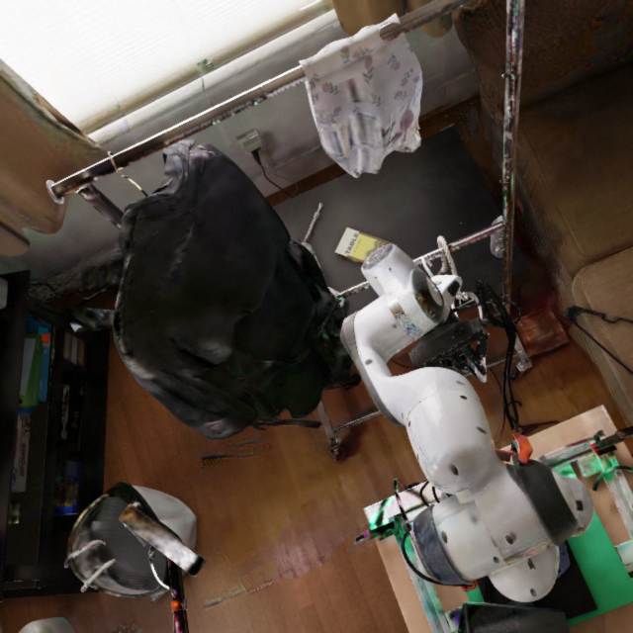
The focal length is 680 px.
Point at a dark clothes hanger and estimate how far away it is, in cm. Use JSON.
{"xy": [570, 315], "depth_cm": 194.2}
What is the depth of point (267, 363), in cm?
149.7
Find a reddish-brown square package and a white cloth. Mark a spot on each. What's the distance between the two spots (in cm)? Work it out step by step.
Reddish-brown square package: at (539, 337), depth: about 234.8 cm
White cloth: at (350, 96), depth: about 100.2 cm
Gap in the image plane: about 82.1 cm
Depth gap = 234.8 - 100.2 = 134.6 cm
Straight-line distance = sqrt(gap in the image plane^2 + depth gap^2) = sqrt(82.1^2 + 134.6^2) = 157.7 cm
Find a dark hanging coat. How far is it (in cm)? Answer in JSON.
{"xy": [239, 338], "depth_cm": 136.2}
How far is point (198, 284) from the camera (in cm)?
119.8
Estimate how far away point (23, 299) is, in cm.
231.7
